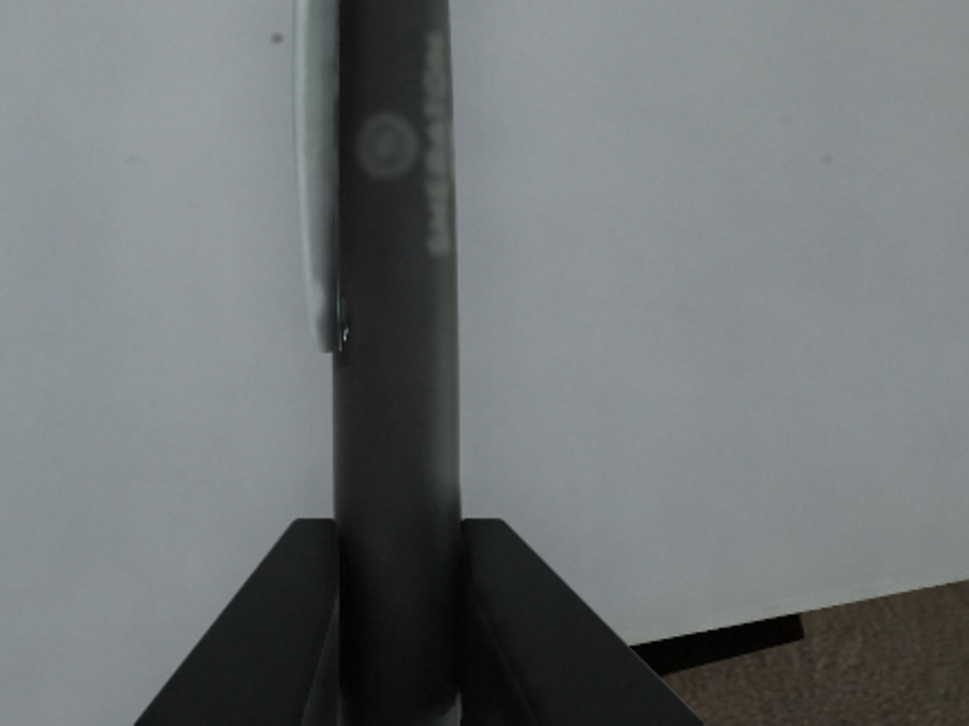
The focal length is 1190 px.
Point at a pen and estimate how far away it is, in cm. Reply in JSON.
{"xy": [394, 177], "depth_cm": 10.4}
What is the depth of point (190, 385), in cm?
16.4
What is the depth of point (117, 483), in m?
0.16
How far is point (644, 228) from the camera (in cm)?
16.4
